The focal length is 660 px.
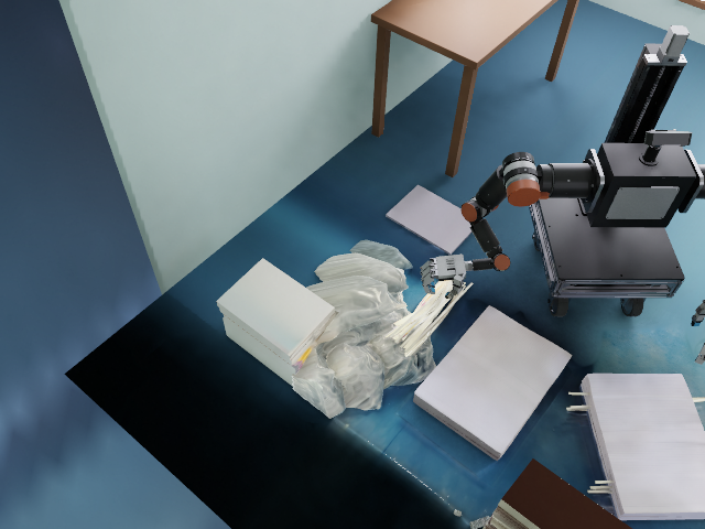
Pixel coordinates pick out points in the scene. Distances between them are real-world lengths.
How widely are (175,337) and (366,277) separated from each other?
2.860 ft

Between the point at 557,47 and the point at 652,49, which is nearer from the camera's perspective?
the point at 652,49

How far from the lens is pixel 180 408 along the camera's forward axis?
2.680 metres

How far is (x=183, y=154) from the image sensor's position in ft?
8.709

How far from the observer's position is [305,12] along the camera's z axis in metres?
2.805

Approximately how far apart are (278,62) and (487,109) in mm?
1548

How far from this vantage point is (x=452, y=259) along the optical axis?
108.35 inches

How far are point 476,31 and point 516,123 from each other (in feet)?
2.844

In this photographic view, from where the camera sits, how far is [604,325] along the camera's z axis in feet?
9.750

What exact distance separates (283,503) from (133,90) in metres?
1.572

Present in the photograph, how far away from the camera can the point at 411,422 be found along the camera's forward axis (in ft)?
8.734

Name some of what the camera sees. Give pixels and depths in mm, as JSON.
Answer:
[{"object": "clear plastic bag", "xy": [421, 365], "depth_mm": 2779}]

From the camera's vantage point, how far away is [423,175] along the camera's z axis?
3.547 metres

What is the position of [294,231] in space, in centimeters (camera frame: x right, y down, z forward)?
(-28.6, -16.1, 328.0)

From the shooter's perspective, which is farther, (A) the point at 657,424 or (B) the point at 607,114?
(B) the point at 607,114

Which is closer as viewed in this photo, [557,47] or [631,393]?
[631,393]

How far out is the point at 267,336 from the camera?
101.95 inches

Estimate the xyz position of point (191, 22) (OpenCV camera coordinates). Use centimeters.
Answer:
(-56.8, -85.1, 233.2)
